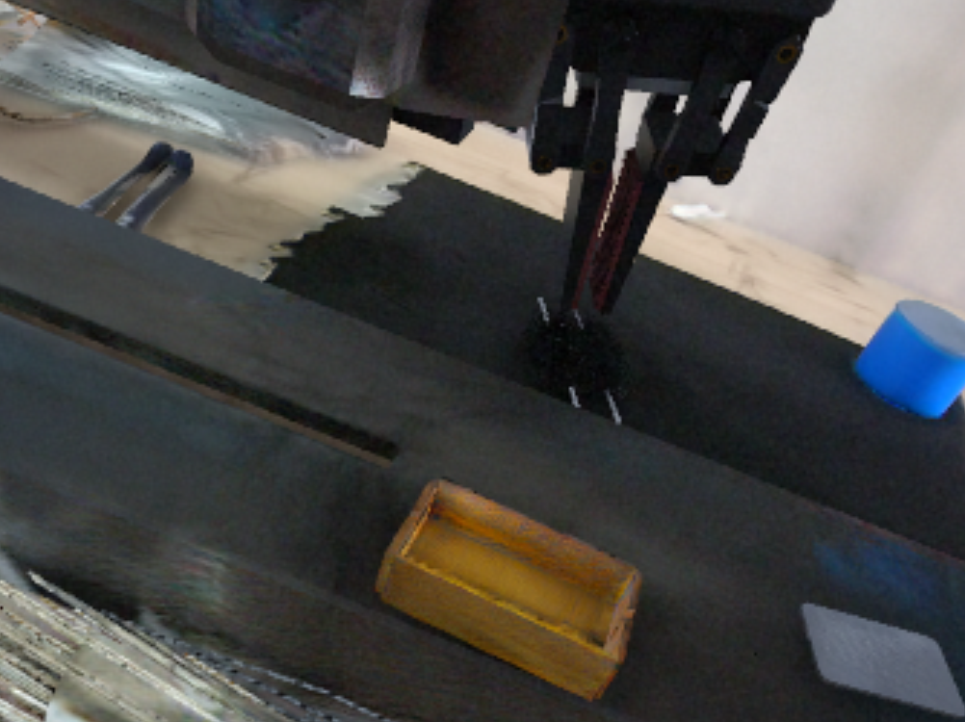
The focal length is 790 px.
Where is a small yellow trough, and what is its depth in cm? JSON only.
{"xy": [541, 570], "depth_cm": 18.3}
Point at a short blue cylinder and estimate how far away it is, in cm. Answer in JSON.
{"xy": [923, 348], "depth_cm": 37.5}
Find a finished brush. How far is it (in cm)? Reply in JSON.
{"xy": [608, 362], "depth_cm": 31.8}
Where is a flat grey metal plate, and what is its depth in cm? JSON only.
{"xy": [914, 659], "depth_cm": 19.7}
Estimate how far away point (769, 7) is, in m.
0.23
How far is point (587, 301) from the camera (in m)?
0.39
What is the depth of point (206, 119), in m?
0.41
